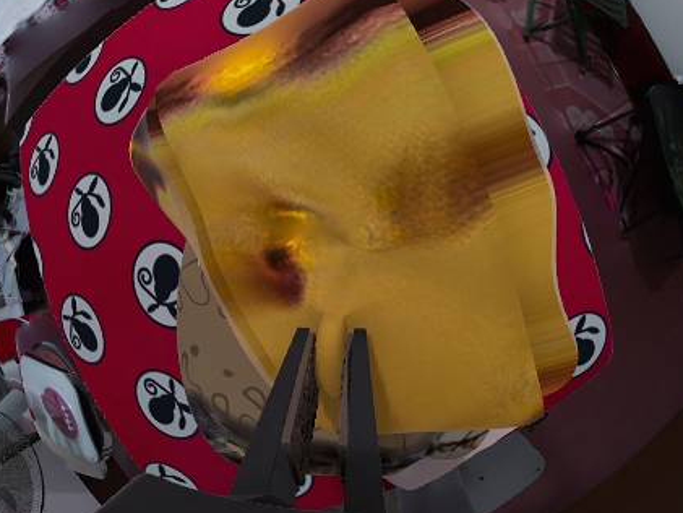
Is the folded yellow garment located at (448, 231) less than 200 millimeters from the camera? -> yep
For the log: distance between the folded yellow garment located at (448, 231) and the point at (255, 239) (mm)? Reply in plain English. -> Taking depth into account, the folded yellow garment located at (448, 231) and the point at (255, 239) are 69 millimeters apart.
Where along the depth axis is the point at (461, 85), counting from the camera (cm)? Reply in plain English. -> Measured from the camera, the point at (461, 85) is 10.4 centimeters away.
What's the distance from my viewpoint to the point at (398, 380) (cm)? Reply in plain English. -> Along the camera's viewing axis, the point at (398, 380) is 11.7 centimeters out.
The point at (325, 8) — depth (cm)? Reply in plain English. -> In camera coordinates, the point at (325, 8) has a depth of 8.7 centimeters.
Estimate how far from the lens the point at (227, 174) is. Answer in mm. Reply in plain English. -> The depth of the point at (227, 174) is 114 millimeters.
